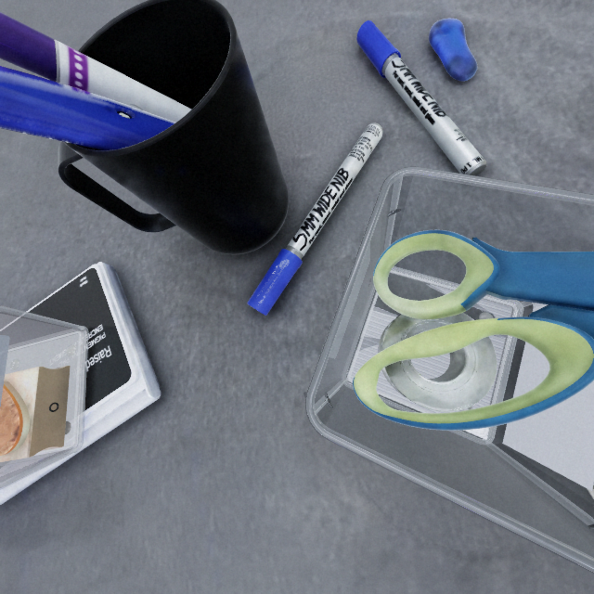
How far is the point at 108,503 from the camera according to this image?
161 millimetres

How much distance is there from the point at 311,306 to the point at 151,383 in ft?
0.40

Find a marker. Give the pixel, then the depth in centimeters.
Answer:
(314,220), 16.5 centimeters

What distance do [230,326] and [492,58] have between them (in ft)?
0.93

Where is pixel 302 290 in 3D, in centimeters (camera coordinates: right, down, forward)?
(0.4, -0.4, 16.9)

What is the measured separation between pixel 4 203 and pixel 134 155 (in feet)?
1.06

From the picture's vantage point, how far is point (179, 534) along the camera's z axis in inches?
5.81

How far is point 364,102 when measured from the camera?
0.651ft

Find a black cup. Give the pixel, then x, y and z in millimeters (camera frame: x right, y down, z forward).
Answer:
(205, 59), at (-47, -121, 122)

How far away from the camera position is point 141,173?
0.309 feet

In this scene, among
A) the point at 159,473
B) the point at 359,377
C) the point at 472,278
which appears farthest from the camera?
the point at 159,473

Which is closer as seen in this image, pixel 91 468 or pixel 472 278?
pixel 472 278

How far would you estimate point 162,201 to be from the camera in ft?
0.37

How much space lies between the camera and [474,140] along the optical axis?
0.17 metres

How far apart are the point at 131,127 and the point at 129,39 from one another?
5.9cm

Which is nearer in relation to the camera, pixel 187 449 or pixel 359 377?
pixel 359 377

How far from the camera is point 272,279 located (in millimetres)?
158

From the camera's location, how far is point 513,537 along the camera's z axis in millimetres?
118

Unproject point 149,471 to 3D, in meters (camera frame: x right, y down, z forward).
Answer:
(-0.098, 0.117, 0.160)
